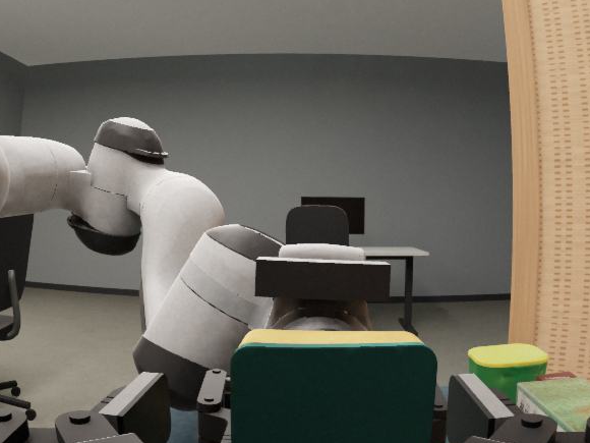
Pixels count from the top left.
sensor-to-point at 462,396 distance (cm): 12.6
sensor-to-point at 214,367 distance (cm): 41.3
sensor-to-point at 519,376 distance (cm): 72.2
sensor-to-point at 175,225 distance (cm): 59.4
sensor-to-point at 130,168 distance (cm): 70.6
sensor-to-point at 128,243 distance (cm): 74.7
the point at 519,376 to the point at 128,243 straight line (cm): 65.4
